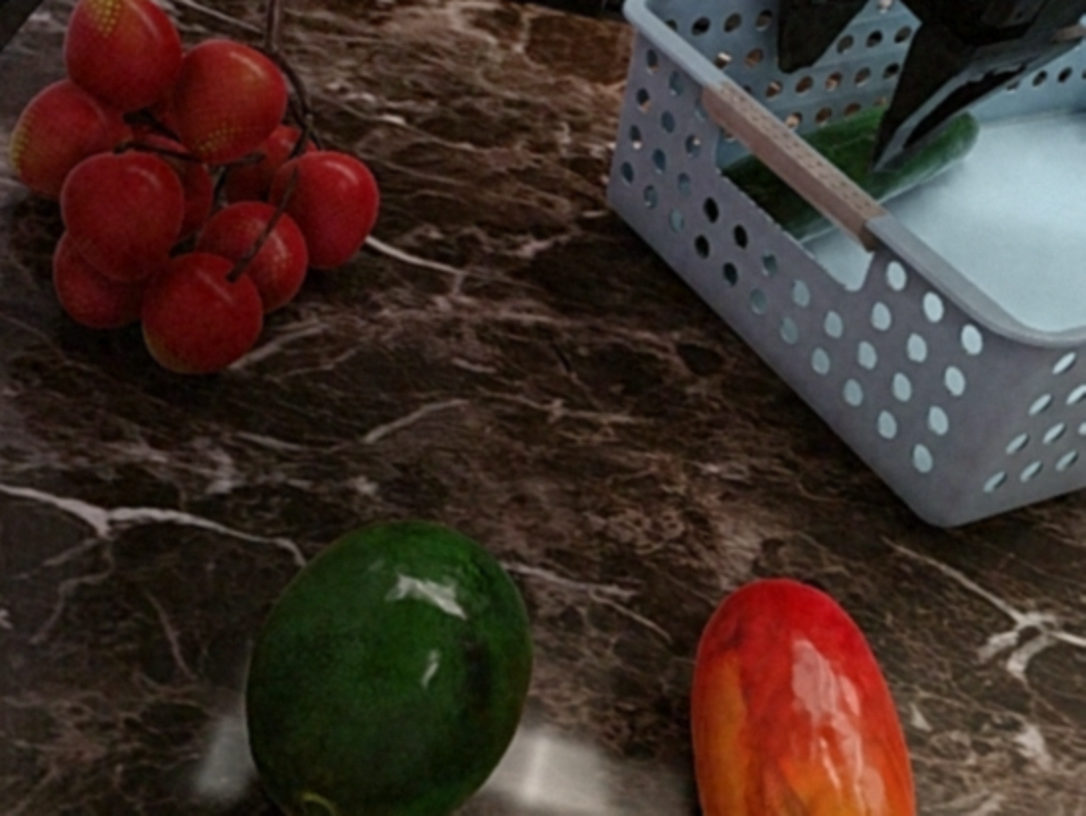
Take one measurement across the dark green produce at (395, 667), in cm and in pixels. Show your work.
Real size ≈ 6.7 cm
Opposite edges: (248, 667), (532, 667)
Apparent size = 532 - 248 = 284 px
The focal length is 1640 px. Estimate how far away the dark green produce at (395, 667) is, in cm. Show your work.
Depth = focal length × real size / apparent size = 1640 × 6.7 / 284 = 38.7 cm
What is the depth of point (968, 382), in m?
0.472
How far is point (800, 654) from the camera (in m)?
0.397
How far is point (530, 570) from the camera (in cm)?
47.4
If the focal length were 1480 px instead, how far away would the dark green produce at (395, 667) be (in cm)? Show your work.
Depth = focal length × real size / apparent size = 1480 × 6.7 / 284 = 34.9 cm
